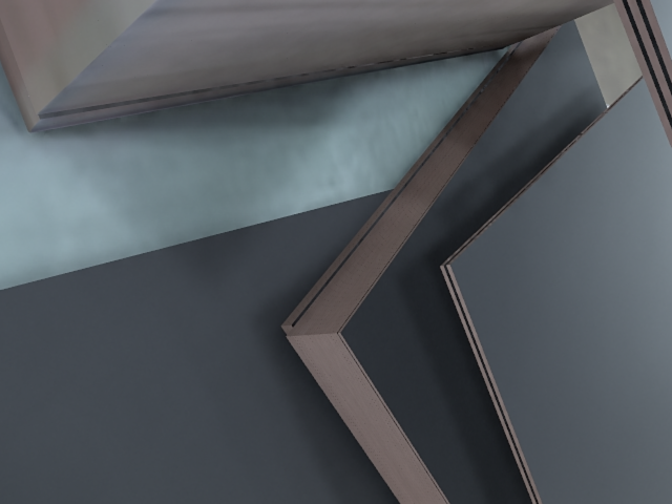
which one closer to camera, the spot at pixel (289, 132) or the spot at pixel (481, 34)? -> the spot at pixel (289, 132)
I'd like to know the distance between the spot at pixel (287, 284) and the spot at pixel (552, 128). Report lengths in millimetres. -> 247 mm
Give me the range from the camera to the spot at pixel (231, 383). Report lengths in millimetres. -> 235 mm
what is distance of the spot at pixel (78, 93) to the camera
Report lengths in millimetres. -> 174 mm
